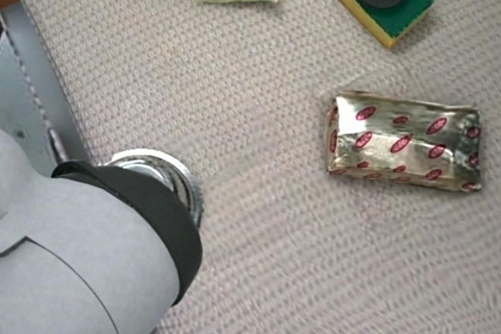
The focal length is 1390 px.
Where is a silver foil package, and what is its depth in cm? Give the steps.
Position in the image: (365, 128)
Edges: (323, 131), (478, 150)
Span in the image = √((478 − 323)² + (150 − 131)²) = 156 px
Physical span ≈ 15.7 cm
Depth = focal length × physical span / span in the image = 1390 × 15.7 / 156 = 139.9 cm
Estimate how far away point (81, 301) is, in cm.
85.6
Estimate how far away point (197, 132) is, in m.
1.447
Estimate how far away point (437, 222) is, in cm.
140.2
